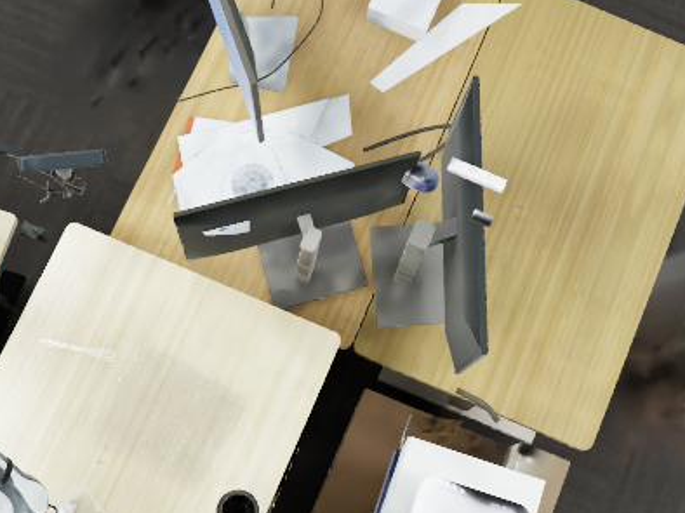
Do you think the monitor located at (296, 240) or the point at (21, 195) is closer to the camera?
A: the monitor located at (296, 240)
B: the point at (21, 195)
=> A
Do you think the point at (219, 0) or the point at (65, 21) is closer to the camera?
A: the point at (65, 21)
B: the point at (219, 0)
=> B
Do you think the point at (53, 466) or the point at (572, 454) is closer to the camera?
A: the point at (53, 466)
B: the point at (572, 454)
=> A
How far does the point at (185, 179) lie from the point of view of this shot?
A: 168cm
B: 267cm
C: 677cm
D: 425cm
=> B
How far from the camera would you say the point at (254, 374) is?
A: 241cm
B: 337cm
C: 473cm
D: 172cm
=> A
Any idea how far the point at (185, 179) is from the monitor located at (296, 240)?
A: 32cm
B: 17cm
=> A
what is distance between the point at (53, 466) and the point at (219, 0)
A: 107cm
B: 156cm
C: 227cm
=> A
